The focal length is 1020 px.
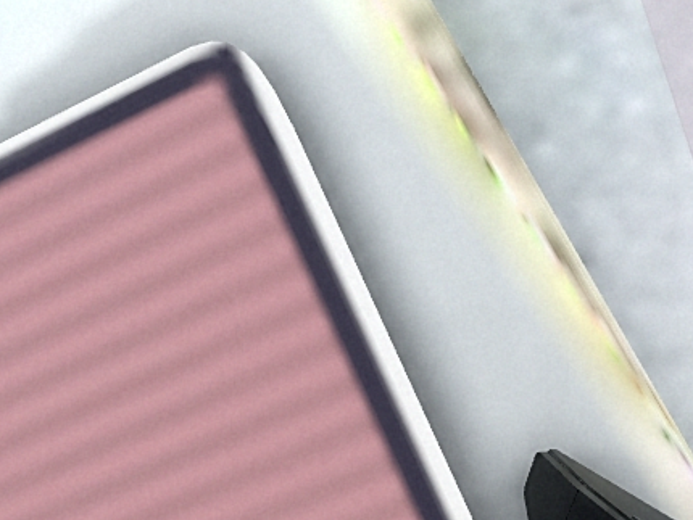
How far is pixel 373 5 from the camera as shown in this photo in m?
0.160

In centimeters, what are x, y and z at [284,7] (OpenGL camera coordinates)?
(-1.0, 4.0, -16.2)

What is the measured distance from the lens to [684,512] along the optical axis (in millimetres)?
156

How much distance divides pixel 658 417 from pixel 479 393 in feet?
0.086

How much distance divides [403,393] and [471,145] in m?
0.039

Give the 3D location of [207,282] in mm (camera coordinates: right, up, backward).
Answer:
(-21, -3, -154)

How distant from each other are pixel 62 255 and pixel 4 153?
0.019 m

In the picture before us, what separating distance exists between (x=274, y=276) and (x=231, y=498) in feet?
0.113

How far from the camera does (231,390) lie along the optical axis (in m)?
0.154

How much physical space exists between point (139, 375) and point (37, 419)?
0.060 ft

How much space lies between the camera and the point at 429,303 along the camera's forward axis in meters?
0.159

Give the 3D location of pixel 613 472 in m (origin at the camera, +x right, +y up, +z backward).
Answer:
(0.040, -0.032, -0.157)

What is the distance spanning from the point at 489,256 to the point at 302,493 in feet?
0.150

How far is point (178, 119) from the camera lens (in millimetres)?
155

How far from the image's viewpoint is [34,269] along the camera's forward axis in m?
0.157

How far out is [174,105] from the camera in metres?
0.155

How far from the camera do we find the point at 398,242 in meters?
0.160

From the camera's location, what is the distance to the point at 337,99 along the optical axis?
0.527ft
